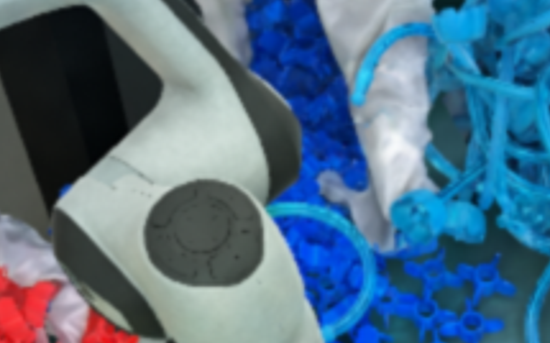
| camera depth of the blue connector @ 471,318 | 123 centimeters. |
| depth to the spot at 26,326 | 124 centimeters. |
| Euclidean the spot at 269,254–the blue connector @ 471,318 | 46 centimeters. |
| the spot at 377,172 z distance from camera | 122 centimeters. |
